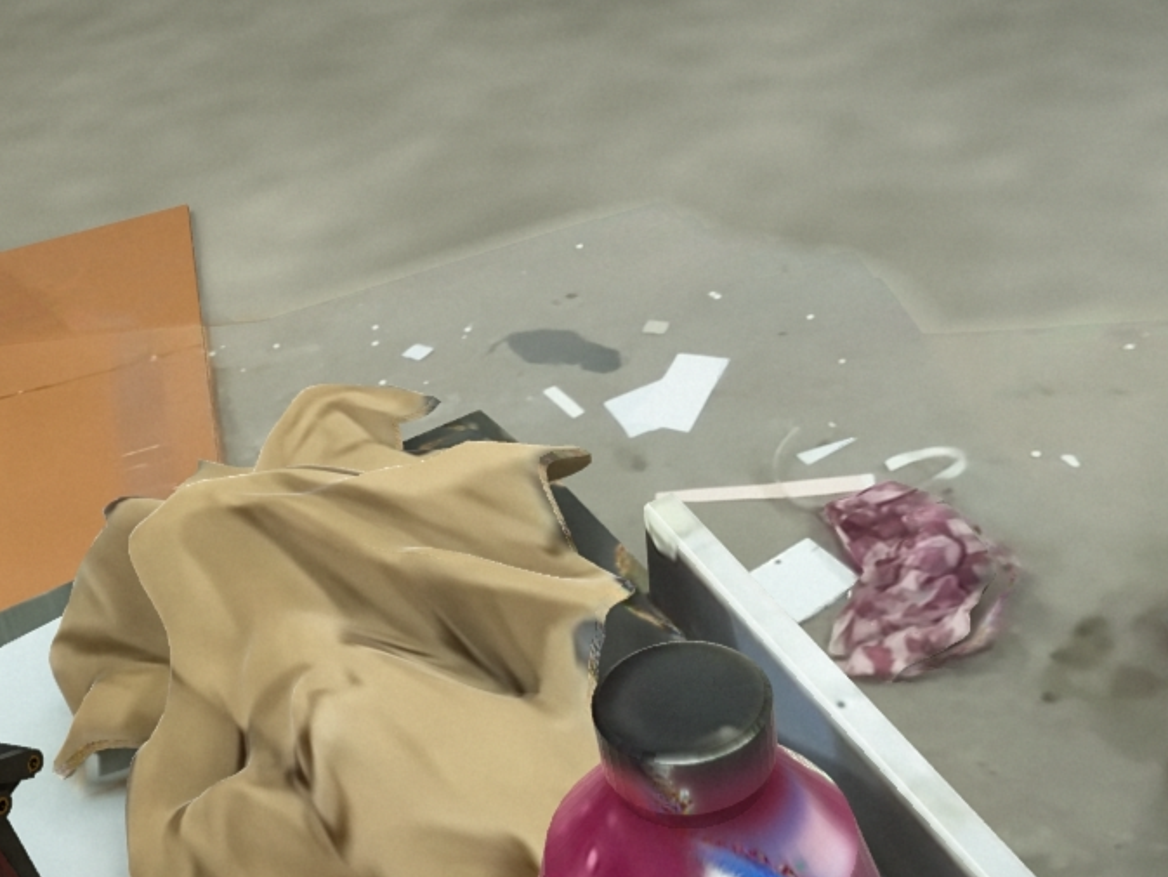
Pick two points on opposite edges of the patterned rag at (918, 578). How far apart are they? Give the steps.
True span ≈ 15.8 cm
Edges: (857, 580), (994, 577)
Span in the image = √((994 − 857)² + (580 − 577)²) = 137 px
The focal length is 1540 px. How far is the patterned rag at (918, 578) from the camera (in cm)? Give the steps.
Depth = focal length × true span / span in the image = 1540 × 15.8 / 137 = 177.6 cm
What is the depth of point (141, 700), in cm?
67.3
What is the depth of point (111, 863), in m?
0.65
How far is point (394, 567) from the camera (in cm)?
63.7
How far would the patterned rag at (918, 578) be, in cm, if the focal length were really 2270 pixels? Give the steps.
Depth = focal length × true span / span in the image = 2270 × 15.8 / 137 = 261.8 cm
